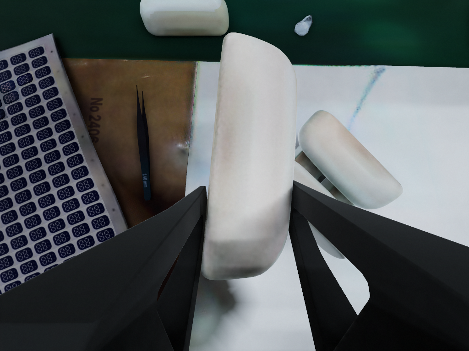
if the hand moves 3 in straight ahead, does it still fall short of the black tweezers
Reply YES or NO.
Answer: YES
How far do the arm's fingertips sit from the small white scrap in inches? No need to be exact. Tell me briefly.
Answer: Something like 11 in.
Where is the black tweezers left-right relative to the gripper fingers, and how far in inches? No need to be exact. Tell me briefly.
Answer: Roughly 4 in left.
